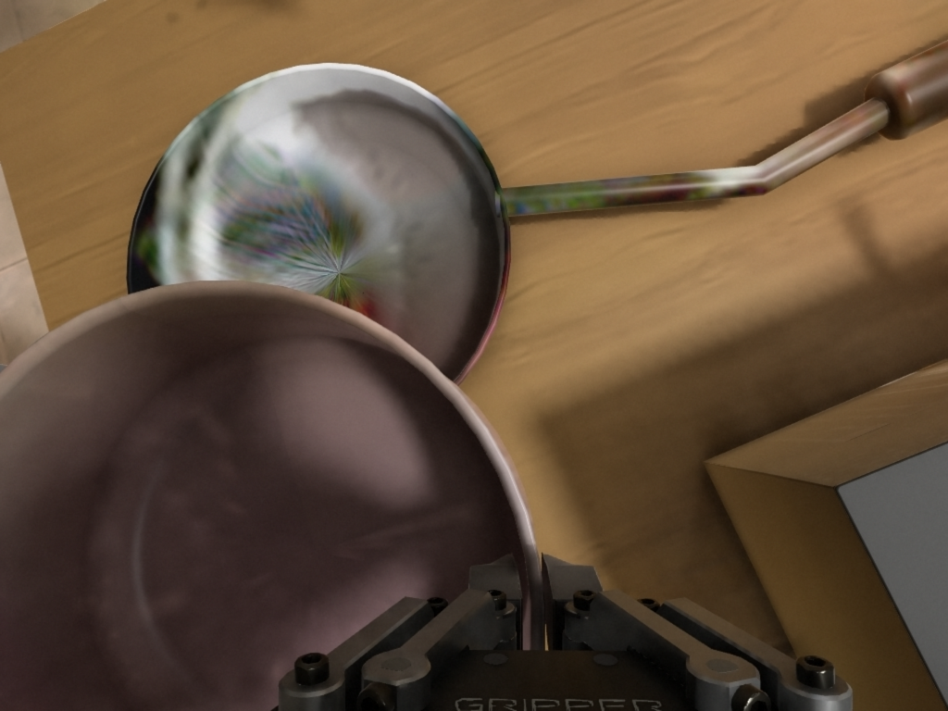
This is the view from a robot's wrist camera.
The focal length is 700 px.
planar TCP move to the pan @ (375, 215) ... 0.074 m to the left; 0.136 m up
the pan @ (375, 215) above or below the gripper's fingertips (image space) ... above
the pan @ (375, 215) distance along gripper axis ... 0.162 m
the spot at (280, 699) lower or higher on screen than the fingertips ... lower
